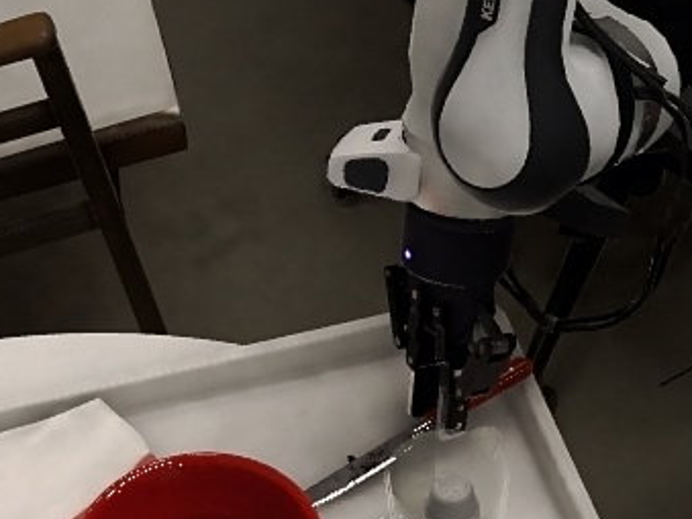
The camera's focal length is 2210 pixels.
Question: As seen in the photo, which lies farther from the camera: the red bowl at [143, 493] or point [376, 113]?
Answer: It's point [376, 113].

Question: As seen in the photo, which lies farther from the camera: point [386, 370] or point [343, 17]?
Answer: It's point [343, 17].

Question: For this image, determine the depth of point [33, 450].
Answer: Around 1.54 m.

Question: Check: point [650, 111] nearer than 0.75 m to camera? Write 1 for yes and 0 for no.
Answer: 0

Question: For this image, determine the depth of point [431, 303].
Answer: Its depth is about 1.51 m.

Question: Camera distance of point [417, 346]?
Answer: Roughly 1.53 m.

